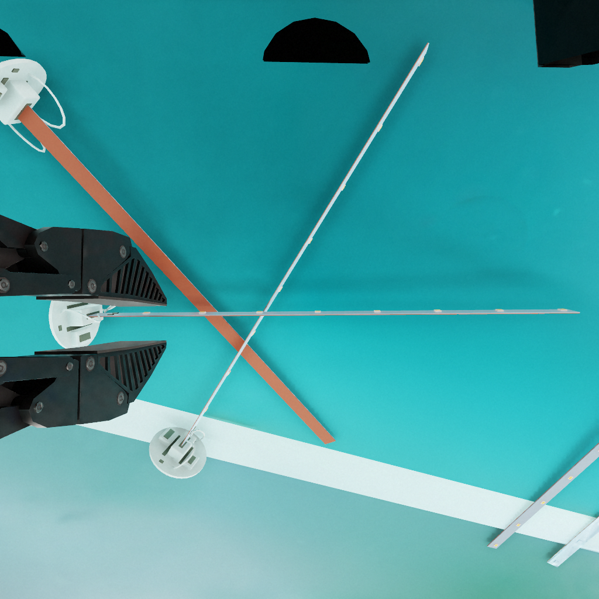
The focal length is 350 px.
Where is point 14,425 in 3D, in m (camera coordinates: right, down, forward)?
(-0.081, 0.036, 0.098)

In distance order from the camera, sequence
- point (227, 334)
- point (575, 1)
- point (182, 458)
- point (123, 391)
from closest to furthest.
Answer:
point (575, 1) → point (123, 391) → point (227, 334) → point (182, 458)

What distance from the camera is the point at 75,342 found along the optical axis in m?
0.202

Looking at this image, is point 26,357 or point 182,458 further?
point 182,458

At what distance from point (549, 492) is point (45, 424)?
0.355 metres

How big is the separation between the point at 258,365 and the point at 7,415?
150 millimetres

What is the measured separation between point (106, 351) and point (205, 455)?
0.503 ft

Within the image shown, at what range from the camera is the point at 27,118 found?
16.8cm

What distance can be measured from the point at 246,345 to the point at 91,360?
10.8 centimetres

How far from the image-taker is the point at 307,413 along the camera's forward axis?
0.256 m

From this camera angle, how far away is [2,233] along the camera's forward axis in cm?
9.5

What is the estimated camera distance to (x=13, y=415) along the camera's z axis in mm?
98

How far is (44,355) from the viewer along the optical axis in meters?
0.125

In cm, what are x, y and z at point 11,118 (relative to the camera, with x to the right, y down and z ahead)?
(-13.8, -8.7, 16.5)

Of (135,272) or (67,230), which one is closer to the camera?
(67,230)

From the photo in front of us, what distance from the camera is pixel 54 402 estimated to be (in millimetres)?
110

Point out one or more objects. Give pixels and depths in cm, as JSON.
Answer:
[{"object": "led strip", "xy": [77, 328], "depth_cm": 20.7}]

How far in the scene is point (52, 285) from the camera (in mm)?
109
